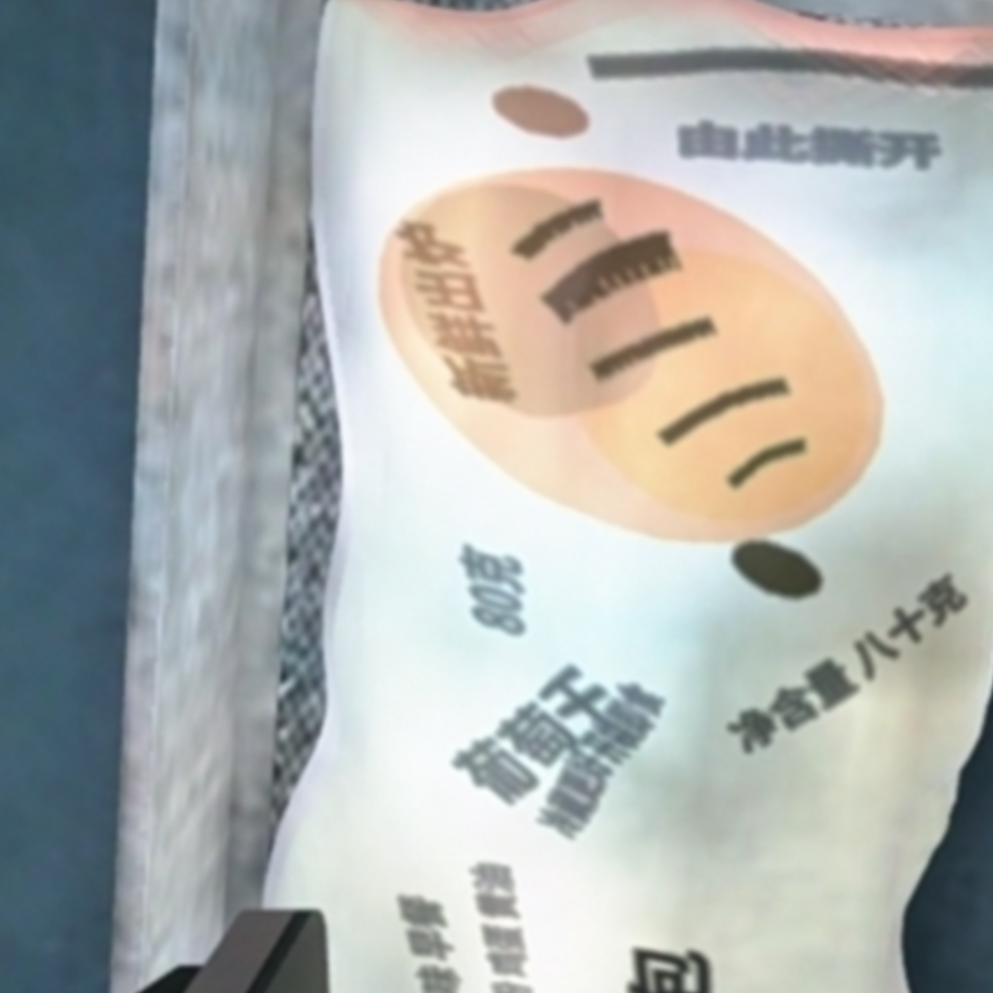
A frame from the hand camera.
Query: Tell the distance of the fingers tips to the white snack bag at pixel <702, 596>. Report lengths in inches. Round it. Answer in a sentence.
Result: Measured from the fingertips, the white snack bag is 2 inches away.
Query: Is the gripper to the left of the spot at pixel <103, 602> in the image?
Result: no
